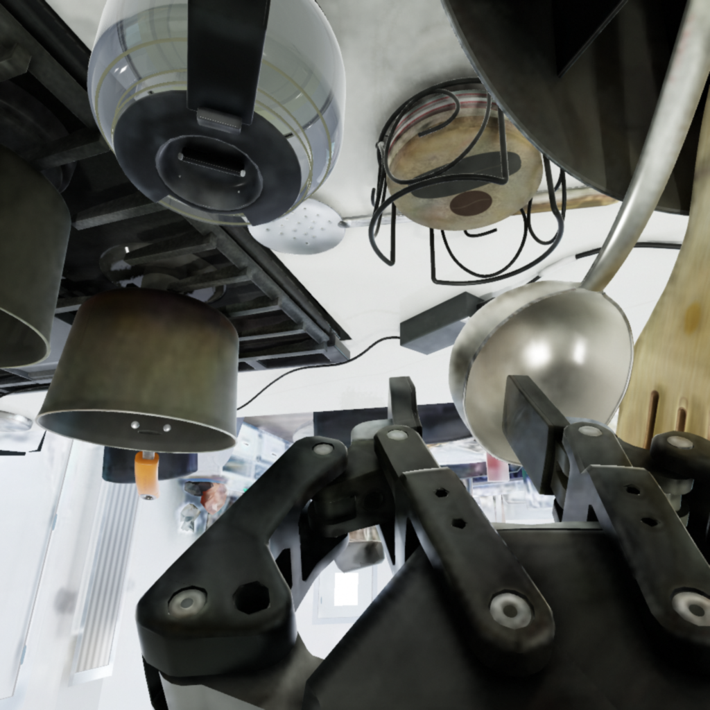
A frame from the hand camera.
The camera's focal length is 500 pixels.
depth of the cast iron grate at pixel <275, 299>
I'd estimate 52.4 centimetres.
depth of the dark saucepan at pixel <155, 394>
I'd estimate 43.9 centimetres.
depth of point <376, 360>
I'd estimate 74.7 centimetres.
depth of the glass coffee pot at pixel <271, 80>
I'd estimate 21.7 centimetres.
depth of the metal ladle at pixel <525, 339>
I'd estimate 21.4 centimetres.
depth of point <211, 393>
I'd estimate 47.6 centimetres.
